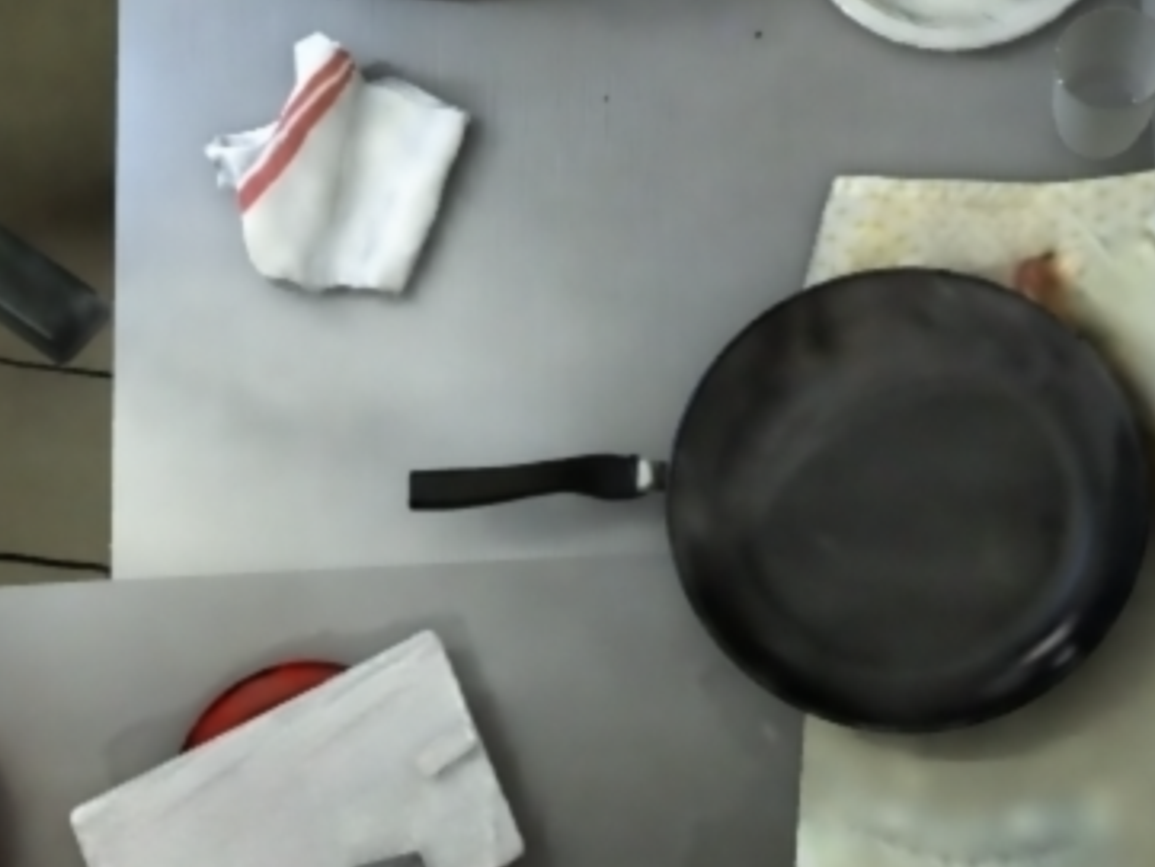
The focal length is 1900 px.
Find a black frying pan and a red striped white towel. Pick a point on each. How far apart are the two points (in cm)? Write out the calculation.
Black frying pan: at (923, 587), depth ≈ 130.1 cm
Red striped white towel: at (324, 206), depth ≈ 144.7 cm
Difference across the image ≈ 50.2 cm
Depth difference = 144.7 - 130.1 = 14.6 cm
Straight-line distance = √(difference across the image² + depth difference²) = √(50.2² + 14.6²) = 52.3 cm
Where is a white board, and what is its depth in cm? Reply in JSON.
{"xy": [334, 859], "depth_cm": 134.8}
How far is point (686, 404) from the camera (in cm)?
131.9
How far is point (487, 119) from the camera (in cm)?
145.1
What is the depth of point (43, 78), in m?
2.615
